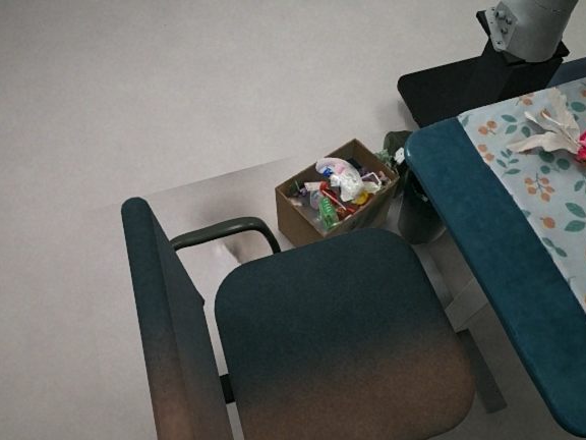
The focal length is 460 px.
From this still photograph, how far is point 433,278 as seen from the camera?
64.80 inches

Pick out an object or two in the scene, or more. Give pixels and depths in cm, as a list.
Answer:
- office chair [389, 353]: 112.5 cm
- white pink feathery ornament [555, 96]: 101.3 cm
- green pack [330, 223]: 144.5 cm
- white bag [351, 189]: 149.4 cm

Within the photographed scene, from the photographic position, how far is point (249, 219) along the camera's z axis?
1199 millimetres

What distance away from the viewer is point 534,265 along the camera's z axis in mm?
936

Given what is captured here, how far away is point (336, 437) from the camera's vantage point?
3.416 ft

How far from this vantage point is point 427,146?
1.081 m

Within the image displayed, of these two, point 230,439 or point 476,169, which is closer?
point 230,439

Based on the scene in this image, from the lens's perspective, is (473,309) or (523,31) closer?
(523,31)

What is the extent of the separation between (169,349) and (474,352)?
3.996 feet

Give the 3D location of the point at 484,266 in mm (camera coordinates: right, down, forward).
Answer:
(388, 94, 936)

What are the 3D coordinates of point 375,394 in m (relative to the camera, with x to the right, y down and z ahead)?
(0.194, 0.409, 1.082)

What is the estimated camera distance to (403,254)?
1.262m

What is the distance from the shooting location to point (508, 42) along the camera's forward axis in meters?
1.190

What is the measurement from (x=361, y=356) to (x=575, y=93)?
33.12 inches

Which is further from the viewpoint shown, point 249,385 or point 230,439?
point 249,385

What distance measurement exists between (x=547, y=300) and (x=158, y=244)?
73.9cm

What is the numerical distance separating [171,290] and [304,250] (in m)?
0.611

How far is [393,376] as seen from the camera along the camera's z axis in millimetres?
1101
